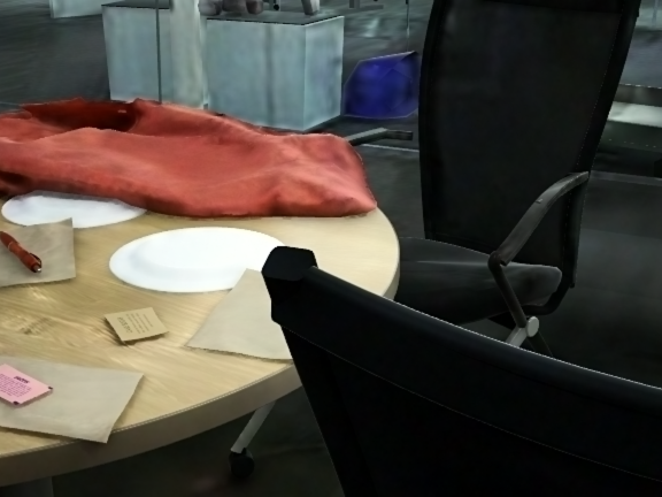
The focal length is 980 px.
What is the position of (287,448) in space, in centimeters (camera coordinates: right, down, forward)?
(-8.9, 41.2, 202.6)

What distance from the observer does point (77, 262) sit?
1038 mm

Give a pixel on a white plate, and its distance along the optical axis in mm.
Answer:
[175,253], 1031 mm

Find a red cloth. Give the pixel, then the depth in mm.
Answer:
[84, 158], 1209 mm

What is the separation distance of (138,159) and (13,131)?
21.3 cm

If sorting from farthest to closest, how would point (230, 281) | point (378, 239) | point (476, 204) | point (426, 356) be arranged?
point (476, 204)
point (378, 239)
point (230, 281)
point (426, 356)

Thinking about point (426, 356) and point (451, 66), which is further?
point (451, 66)

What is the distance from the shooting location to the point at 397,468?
0.52 metres

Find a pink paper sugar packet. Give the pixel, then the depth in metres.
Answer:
(14, 381), 0.775 metres

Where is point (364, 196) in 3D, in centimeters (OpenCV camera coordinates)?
(4.2, -6.4, 121.1)

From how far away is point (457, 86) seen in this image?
6.264 ft

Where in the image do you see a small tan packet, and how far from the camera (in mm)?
(124, 321), 886 mm

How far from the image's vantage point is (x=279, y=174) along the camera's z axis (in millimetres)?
1184

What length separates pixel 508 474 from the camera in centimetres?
45.7

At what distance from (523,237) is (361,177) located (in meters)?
0.33

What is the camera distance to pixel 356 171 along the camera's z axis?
1284 millimetres

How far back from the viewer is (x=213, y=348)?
84.2 centimetres

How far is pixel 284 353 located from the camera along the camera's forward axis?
0.83m

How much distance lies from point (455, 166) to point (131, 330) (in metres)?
1.18

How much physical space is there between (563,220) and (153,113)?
0.80 m

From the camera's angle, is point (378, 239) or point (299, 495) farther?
point (299, 495)
